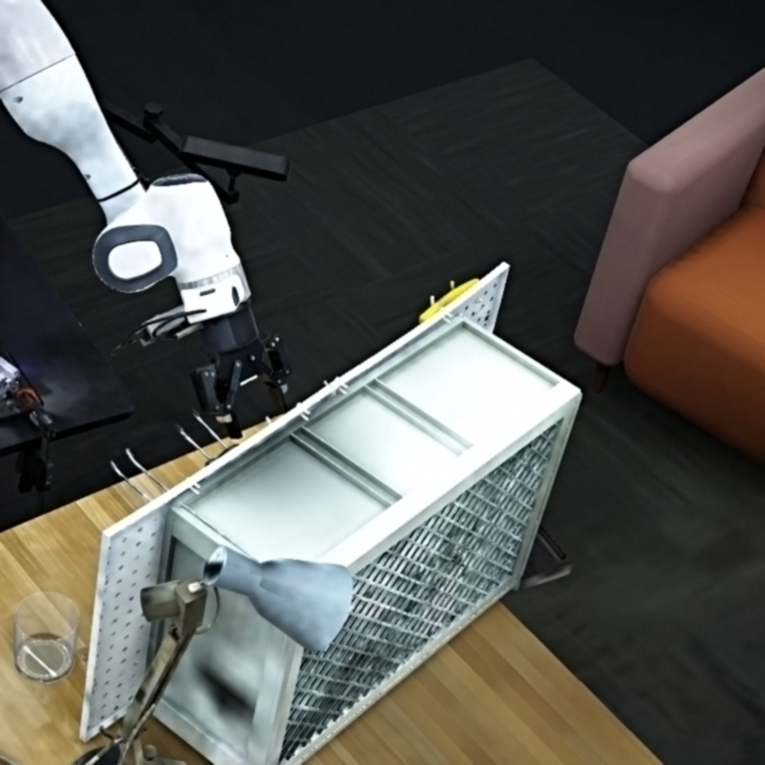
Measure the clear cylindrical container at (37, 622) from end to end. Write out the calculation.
True size ≈ 12.4 cm
Edge pixels: (45, 684), (47, 591)
Size in the image = √((47 - 45)² + (684 - 591)²) = 93 px
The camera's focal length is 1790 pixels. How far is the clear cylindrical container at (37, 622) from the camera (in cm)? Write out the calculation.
Depth = focal length × true size / size in the image = 1790 × 12.4 / 93 = 238.7 cm
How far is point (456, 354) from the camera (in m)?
2.481
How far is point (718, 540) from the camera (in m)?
3.925
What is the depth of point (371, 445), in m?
2.314
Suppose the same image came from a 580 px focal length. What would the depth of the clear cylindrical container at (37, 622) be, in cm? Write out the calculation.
Depth = focal length × true size / size in the image = 580 × 12.4 / 93 = 77.3 cm
